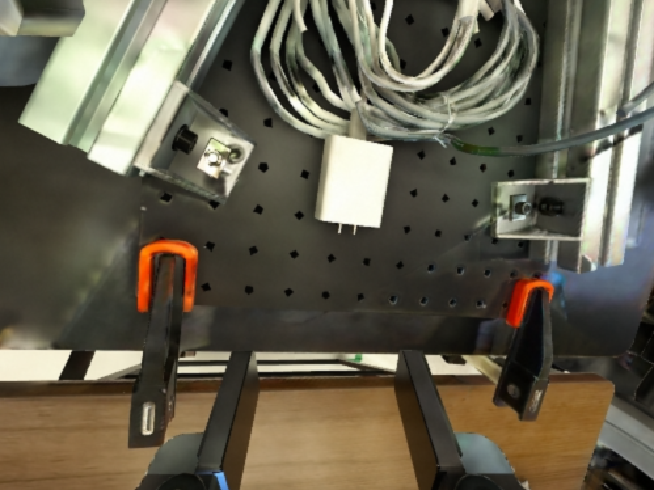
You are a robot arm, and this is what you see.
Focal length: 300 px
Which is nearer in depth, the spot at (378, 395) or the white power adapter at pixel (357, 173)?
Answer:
white power adapter at pixel (357, 173)
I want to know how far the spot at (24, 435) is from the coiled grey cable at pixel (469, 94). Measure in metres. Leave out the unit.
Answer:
0.343
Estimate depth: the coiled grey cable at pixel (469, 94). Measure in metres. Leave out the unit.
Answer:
0.179
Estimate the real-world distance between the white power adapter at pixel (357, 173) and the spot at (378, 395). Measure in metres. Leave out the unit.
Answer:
0.186
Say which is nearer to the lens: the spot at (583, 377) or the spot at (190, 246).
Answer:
spot at (190, 246)
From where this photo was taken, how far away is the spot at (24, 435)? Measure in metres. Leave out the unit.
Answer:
0.183
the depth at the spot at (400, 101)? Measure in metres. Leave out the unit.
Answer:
0.172
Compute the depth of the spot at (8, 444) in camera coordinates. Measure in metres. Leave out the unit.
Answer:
0.181
